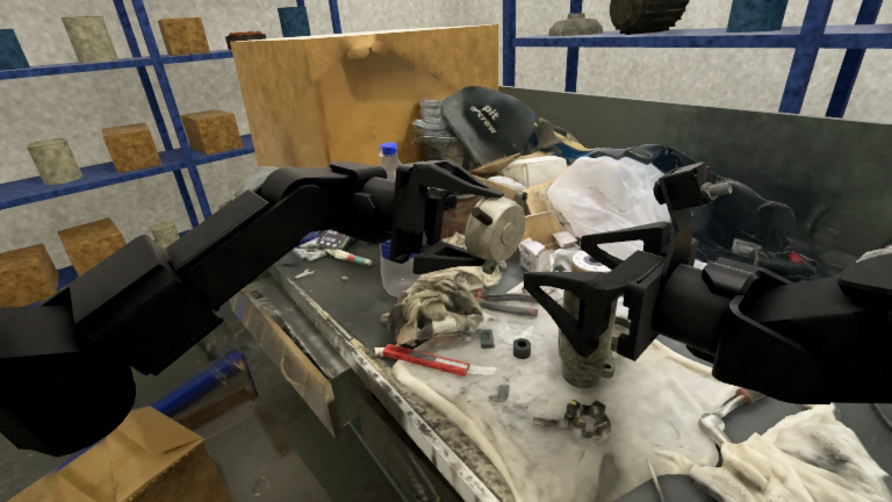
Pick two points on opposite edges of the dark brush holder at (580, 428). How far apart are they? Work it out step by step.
True size ~ 9.0 cm
Opposite edges: (533, 421), (609, 421)
Size in the image = 609 - 533 = 76 px
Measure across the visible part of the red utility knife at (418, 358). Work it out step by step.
True size ~ 17.9 cm
Opposite edges: (375, 349), (491, 374)
Size in the image = sqrt((491 - 375)**2 + (374 - 349)**2) = 119 px
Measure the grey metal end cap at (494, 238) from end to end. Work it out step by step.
True size ~ 7.4 cm
Opposite edges: (493, 273), (496, 197)
Size in the image = sqrt((496 - 493)**2 + (273 - 197)**2) = 76 px
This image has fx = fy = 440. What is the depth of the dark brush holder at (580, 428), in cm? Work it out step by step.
Depth = focal length * true size / size in the image = 440 * 9.0 / 76 = 52.1 cm
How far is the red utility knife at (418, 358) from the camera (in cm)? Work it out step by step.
Depth = focal length * true size / size in the image = 440 * 17.9 / 119 = 66.2 cm
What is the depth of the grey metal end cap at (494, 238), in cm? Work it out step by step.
Depth = focal length * true size / size in the image = 440 * 7.4 / 76 = 42.8 cm
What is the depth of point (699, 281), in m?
0.313
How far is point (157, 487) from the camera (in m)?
1.074
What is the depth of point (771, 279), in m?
0.314
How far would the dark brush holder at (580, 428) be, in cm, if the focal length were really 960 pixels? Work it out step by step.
Depth = focal length * true size / size in the image = 960 * 9.0 / 76 = 113.7 cm
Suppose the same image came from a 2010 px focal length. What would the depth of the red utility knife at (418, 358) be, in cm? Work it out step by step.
Depth = focal length * true size / size in the image = 2010 * 17.9 / 119 = 302.3 cm
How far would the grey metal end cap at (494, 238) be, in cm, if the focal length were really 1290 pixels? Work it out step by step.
Depth = focal length * true size / size in the image = 1290 * 7.4 / 76 = 125.6 cm
